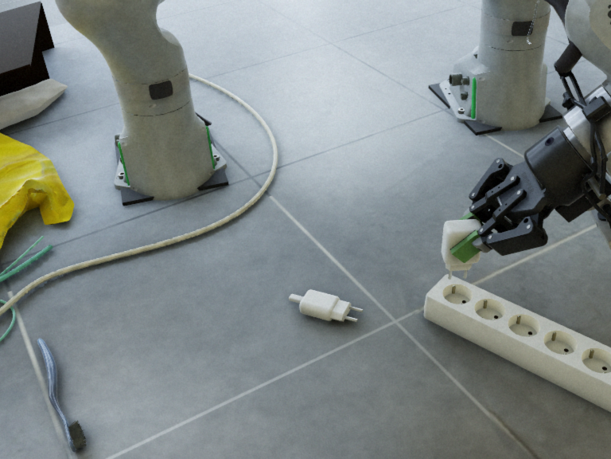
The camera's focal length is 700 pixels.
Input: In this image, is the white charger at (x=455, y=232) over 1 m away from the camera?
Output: no
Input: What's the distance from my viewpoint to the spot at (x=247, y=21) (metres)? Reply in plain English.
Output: About 1.726 m from the camera.
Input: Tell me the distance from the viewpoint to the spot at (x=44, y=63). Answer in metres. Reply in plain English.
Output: Depth: 1.469 m.
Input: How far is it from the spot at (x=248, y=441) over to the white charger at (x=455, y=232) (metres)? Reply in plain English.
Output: I'd say 0.320 m.
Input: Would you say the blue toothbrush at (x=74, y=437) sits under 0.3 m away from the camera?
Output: no
